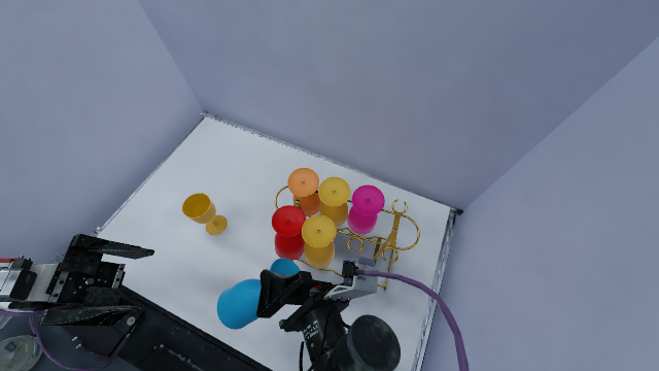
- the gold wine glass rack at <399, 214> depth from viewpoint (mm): 597
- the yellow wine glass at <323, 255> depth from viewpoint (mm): 633
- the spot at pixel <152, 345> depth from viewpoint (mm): 757
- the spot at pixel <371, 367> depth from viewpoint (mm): 256
